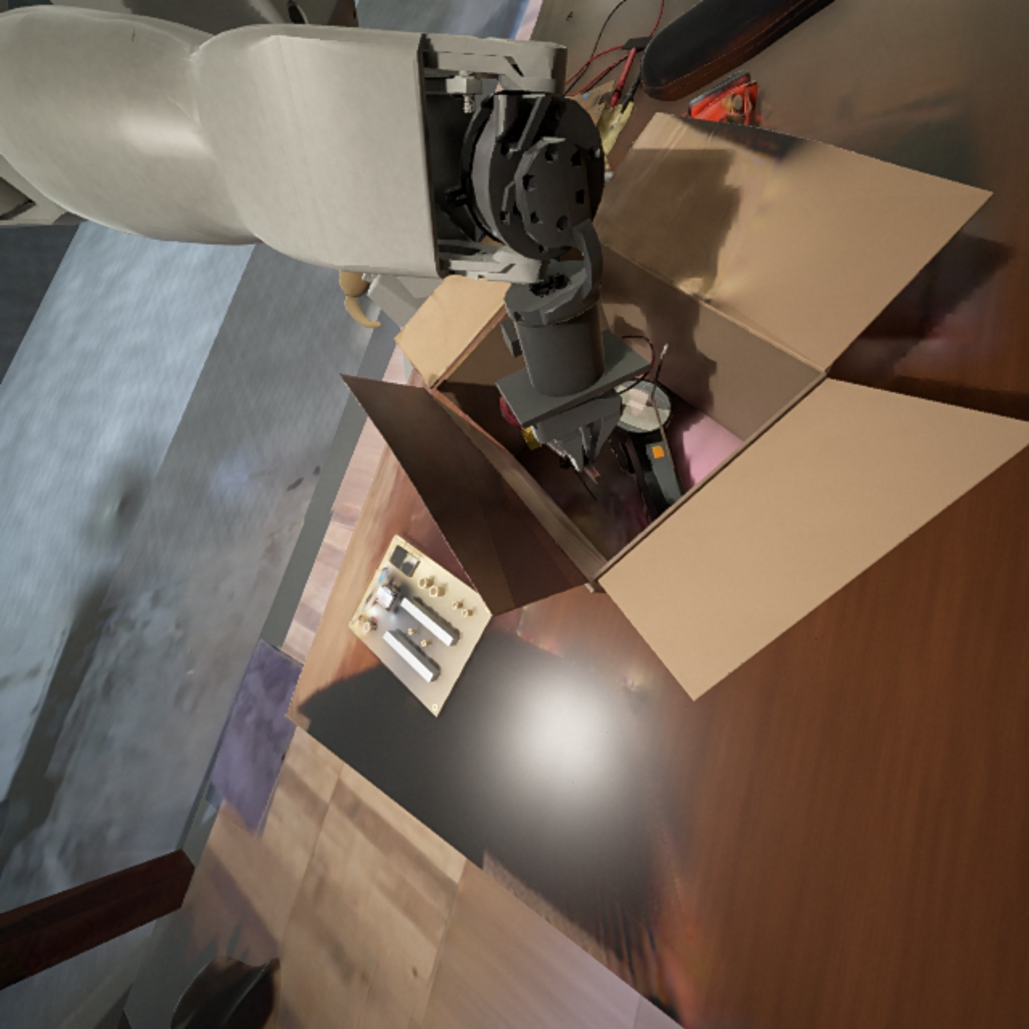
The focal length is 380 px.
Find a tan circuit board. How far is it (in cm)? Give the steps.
Pixel: (444, 632)
Edge pixels: (387, 665), (451, 575)
Span in pixels = √((451 − 387)² + (665 − 575)²) = 110 px
Real span ≈ 16.6 cm
Distance = focal length × real span / span in pixels = 380 × 16.6 / 110 = 57.3 cm
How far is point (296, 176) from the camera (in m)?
0.195
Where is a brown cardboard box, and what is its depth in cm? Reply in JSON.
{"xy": [695, 203], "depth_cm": 30.7}
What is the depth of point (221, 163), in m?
0.204
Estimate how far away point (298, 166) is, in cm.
19.2
